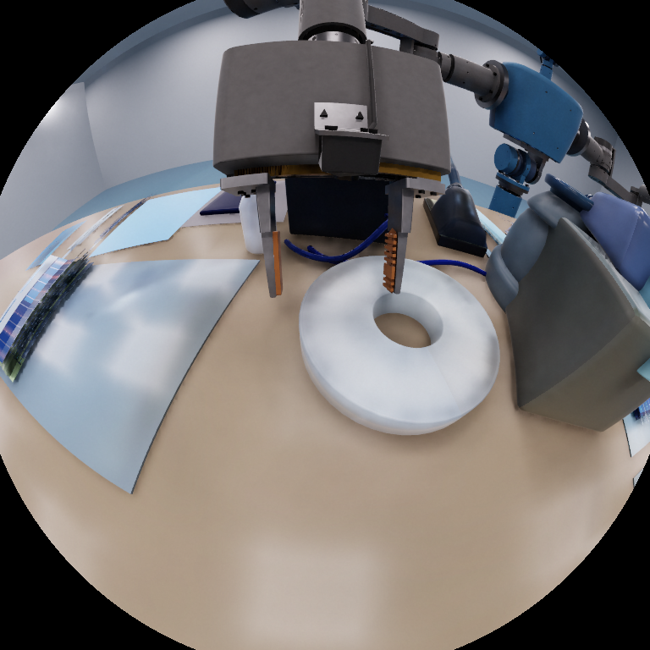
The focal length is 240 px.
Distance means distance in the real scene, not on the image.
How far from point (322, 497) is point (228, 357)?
0.376 feet

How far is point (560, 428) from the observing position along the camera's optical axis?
0.12 m

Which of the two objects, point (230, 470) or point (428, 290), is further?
point (428, 290)

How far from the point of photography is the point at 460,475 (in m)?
0.11

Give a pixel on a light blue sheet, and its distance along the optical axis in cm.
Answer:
[150,226], 32.0 cm

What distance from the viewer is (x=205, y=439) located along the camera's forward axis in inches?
4.95

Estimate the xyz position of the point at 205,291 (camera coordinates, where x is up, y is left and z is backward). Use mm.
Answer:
(32, 114, -208)

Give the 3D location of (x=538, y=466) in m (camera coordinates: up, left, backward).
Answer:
(-0.106, -0.160, -0.106)

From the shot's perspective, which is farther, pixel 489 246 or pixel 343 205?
pixel 489 246

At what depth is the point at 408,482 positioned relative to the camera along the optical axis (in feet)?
0.37

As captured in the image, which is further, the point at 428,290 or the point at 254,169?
the point at 428,290

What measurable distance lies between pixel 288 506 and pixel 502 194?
2.939 feet

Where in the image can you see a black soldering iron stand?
[447, 216]

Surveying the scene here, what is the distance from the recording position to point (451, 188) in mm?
280

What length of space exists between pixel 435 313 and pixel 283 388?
125 mm

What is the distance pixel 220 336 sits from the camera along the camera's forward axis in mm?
178

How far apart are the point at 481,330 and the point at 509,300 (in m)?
0.08

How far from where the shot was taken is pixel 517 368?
5.98 inches

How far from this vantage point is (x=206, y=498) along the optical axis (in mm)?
102
